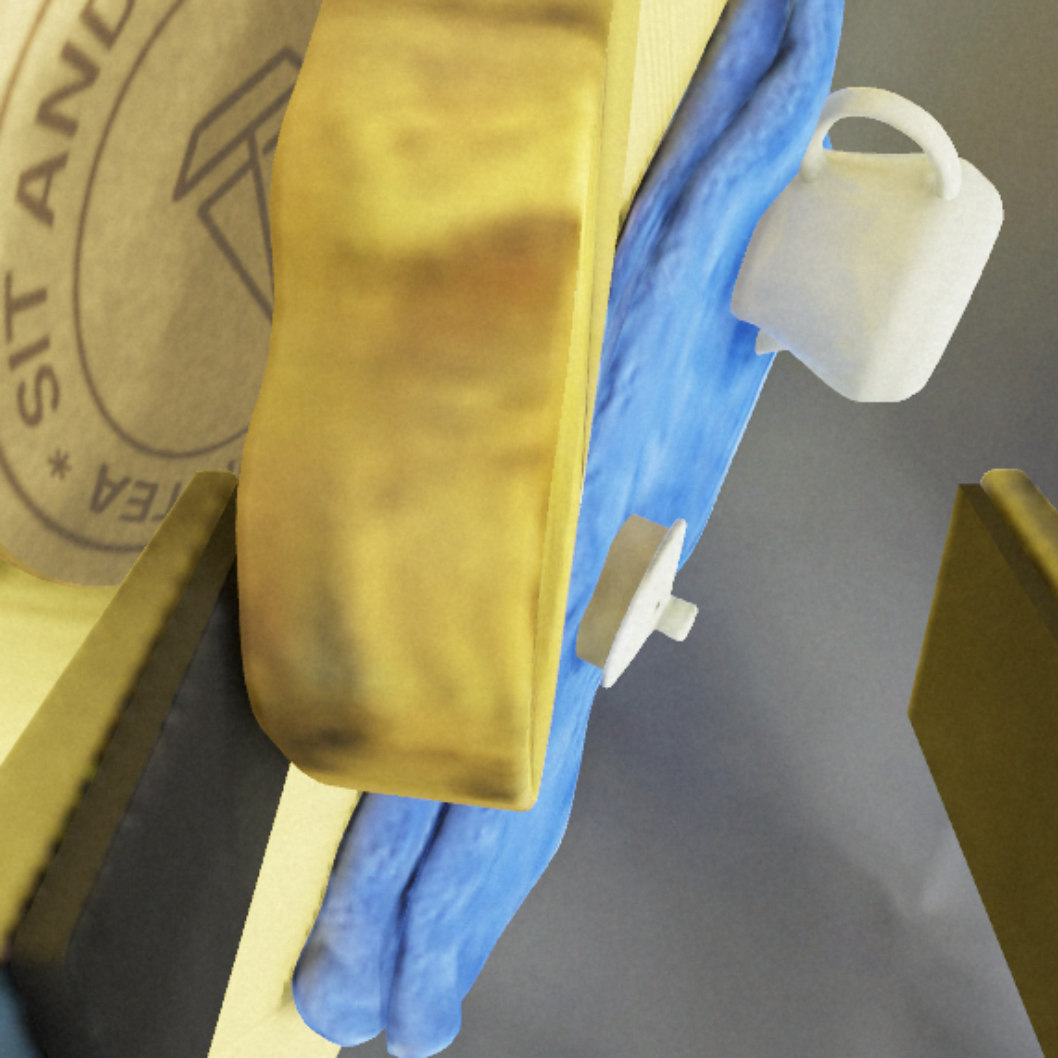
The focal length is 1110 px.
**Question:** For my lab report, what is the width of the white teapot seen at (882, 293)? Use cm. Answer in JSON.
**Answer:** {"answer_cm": 6.9}

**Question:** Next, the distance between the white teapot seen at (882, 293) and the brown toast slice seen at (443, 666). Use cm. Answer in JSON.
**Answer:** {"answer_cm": 29.1}

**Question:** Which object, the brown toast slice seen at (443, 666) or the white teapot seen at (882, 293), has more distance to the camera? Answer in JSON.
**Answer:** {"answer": "white teapot"}

